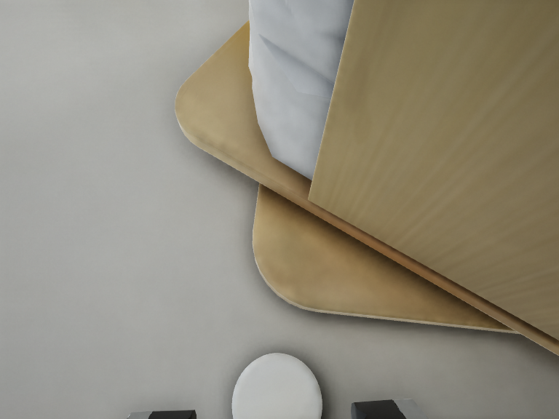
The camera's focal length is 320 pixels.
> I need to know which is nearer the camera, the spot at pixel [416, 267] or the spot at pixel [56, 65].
spot at pixel [416, 267]
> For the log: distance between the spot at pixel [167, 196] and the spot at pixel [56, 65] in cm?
10.6
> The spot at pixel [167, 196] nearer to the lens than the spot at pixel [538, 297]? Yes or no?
no
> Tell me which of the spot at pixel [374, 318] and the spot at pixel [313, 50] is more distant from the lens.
spot at pixel [374, 318]
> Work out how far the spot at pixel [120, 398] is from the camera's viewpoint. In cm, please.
10.9
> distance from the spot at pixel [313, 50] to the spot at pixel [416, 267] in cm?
7.7
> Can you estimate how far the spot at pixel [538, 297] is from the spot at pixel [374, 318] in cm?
5.1
